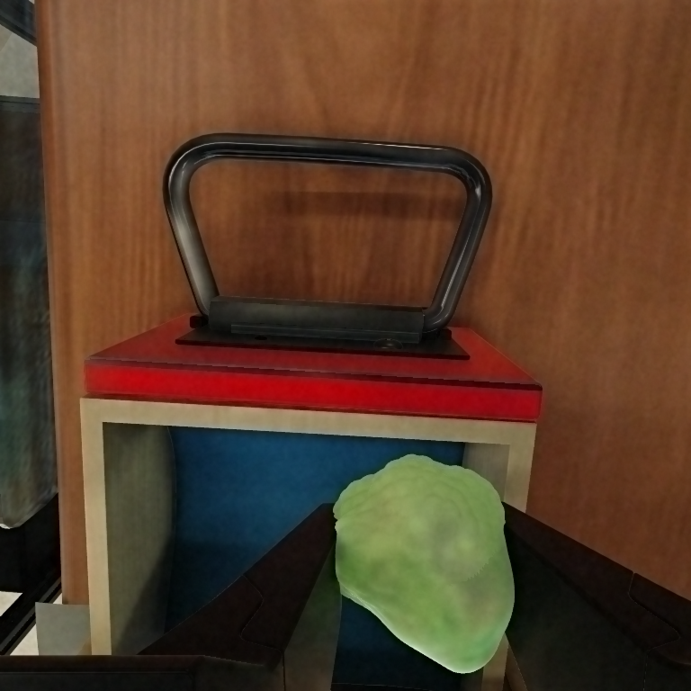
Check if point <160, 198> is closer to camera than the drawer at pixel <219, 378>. no
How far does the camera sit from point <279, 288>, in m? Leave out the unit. 0.208
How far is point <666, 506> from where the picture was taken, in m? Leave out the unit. 0.223
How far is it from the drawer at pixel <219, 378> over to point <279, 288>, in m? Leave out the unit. 0.086
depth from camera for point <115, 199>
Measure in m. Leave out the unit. 0.202
